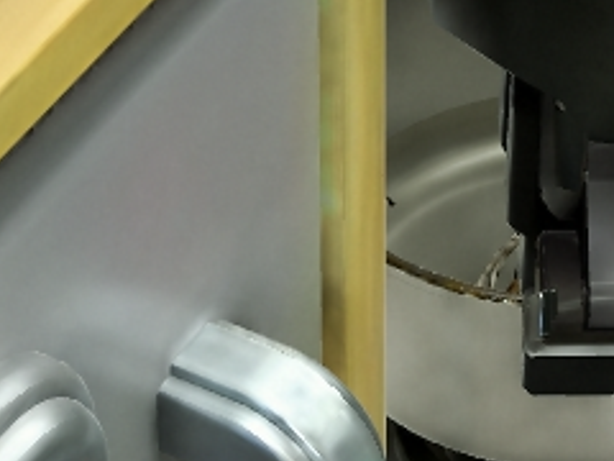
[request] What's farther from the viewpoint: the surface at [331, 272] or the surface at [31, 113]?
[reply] the surface at [331, 272]
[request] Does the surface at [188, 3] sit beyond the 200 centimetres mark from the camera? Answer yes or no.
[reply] no
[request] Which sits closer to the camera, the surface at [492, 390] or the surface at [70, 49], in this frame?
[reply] the surface at [70, 49]
